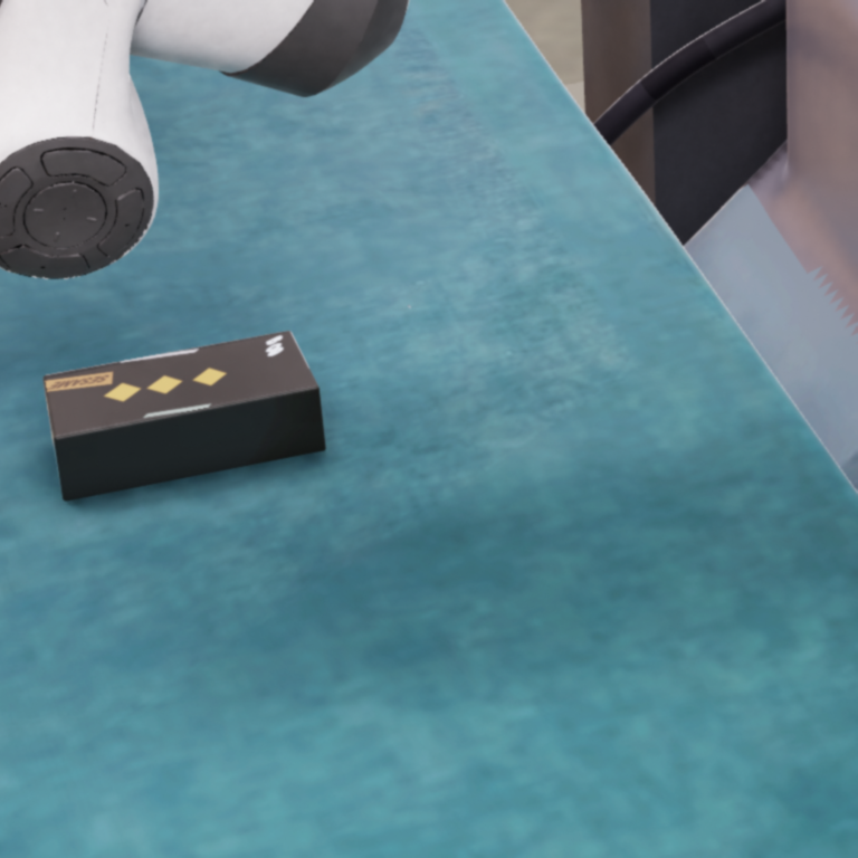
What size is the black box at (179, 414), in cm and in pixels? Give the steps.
Actual size: about 11.3 cm
Endpoints: (52, 438), (319, 389)
Apparent size = sqrt((319 - 52)^2 + (438 - 389)^2) = 271 px
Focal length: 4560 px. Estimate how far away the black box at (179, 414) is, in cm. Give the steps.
Distance = focal length * actual size / apparent size = 4560 * 11.3 / 271 = 190.1 cm
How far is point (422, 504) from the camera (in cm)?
187.8
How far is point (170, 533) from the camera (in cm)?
187.3
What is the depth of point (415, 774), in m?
1.73
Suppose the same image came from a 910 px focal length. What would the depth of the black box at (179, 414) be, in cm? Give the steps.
Distance = focal length * actual size / apparent size = 910 * 11.3 / 271 = 37.9 cm
